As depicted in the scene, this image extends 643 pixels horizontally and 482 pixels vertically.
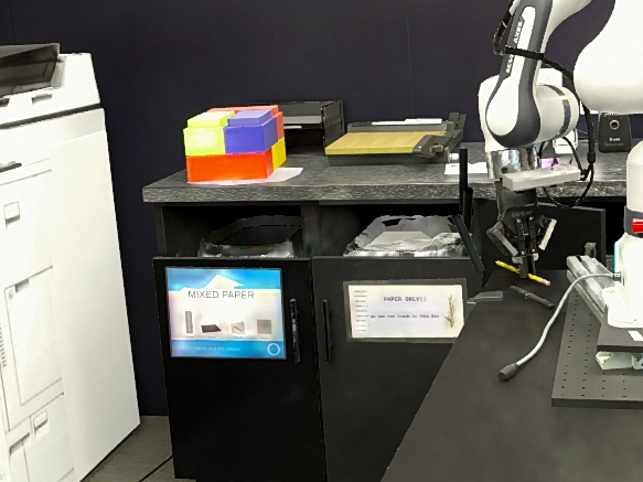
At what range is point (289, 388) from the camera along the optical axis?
2.503 meters

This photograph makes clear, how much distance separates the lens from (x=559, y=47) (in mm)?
2707

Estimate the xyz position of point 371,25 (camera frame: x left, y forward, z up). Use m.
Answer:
(-0.139, 2.836, 0.605)

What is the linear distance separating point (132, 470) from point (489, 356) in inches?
69.41

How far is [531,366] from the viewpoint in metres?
1.398

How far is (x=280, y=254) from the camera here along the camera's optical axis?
2.504m

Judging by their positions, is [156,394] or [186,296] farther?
[156,394]

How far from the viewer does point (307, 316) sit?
8.016ft

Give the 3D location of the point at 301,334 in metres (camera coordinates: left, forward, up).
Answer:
(0.047, 2.459, -0.226)

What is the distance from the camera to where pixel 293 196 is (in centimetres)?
236.6

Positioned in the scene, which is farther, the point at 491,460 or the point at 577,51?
the point at 577,51

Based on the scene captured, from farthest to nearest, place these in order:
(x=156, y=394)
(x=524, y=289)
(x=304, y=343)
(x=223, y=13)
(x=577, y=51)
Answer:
(x=156, y=394) > (x=223, y=13) > (x=577, y=51) > (x=304, y=343) > (x=524, y=289)

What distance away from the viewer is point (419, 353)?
238.7 centimetres

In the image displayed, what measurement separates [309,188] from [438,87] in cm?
66.9

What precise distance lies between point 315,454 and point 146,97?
3.991 feet

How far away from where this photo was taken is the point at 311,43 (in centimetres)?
289.6

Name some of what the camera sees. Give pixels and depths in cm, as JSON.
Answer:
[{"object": "big red toy brick", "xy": [252, 163], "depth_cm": 244.8}, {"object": "paper trimmer", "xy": [403, 135], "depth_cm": 268.9}]

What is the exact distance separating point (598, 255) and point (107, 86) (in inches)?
65.75
